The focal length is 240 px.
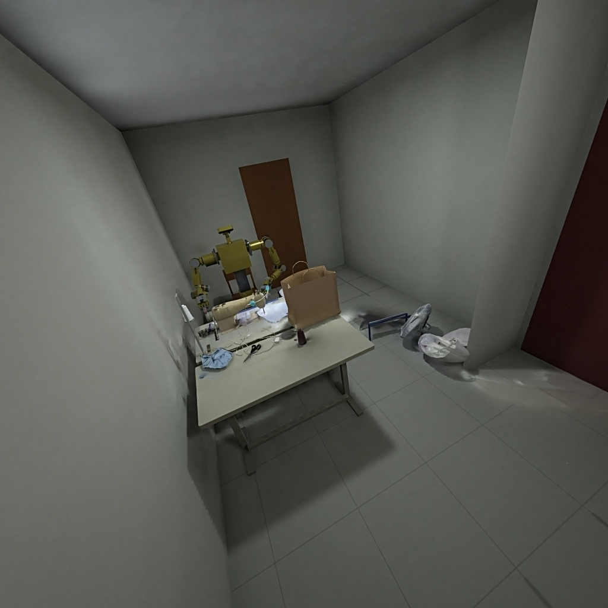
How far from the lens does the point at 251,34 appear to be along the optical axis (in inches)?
59.23

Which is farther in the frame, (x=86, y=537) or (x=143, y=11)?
(x=143, y=11)

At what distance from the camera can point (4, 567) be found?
446 millimetres

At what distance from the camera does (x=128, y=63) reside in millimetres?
1555

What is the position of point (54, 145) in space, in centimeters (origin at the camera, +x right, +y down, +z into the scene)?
(-126.0, -79.8, 121.8)

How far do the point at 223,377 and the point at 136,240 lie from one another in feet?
4.498

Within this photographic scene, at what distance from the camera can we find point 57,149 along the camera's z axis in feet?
4.073

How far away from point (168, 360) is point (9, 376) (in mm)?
1179

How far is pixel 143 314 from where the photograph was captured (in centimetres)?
156.8

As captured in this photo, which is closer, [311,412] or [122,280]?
[122,280]

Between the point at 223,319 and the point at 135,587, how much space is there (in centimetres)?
158.0

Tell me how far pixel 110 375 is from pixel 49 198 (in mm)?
789

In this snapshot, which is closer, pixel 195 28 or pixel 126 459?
pixel 126 459

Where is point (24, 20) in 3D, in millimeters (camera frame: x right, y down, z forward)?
(-1225, -1240, 1056)

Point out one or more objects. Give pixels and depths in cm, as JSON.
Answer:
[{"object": "beige sewing machine", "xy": [228, 309], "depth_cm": 208.1}, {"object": "light blue crumpled cloth", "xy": [221, 358], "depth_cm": 178.3}, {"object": "brown paper bag", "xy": [301, 298], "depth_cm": 186.3}]

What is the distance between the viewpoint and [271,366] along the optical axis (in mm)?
1675

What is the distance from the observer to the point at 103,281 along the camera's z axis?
1.204 m

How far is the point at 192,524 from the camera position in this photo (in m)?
1.188
